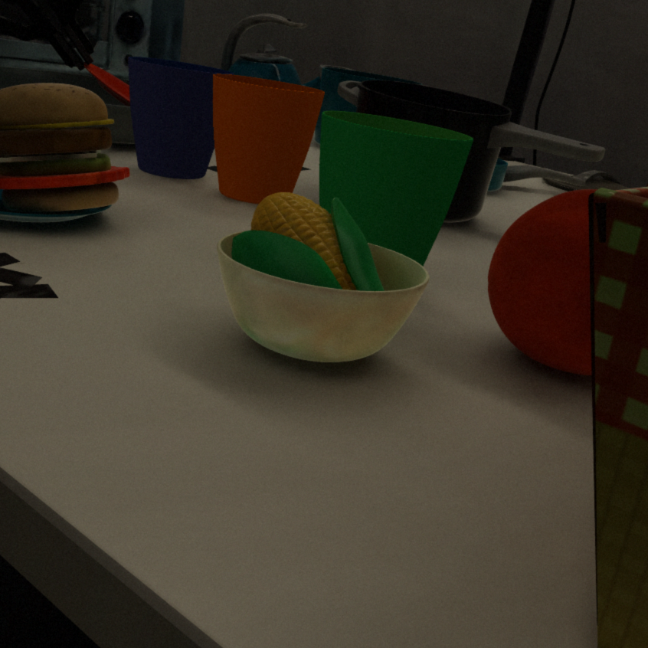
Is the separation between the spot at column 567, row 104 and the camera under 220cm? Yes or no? Yes
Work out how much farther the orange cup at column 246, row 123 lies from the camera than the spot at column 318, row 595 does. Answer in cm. 36.4
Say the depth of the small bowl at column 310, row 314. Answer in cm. 28.8
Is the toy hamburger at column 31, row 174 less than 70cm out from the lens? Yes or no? Yes
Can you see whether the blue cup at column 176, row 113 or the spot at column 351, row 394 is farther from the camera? blue cup at column 176, row 113
